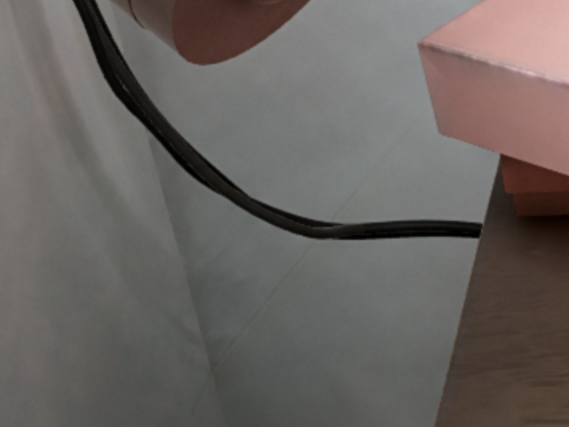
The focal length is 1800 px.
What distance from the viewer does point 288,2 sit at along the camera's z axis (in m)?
0.322

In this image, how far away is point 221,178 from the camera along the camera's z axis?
642mm

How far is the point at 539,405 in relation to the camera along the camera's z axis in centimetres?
47.0

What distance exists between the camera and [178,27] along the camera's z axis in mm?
291

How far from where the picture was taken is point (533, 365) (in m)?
0.486

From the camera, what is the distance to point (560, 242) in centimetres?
53.7

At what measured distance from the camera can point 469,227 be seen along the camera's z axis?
2.176 ft

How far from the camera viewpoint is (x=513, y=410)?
18.54 inches

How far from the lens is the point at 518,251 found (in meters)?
0.537
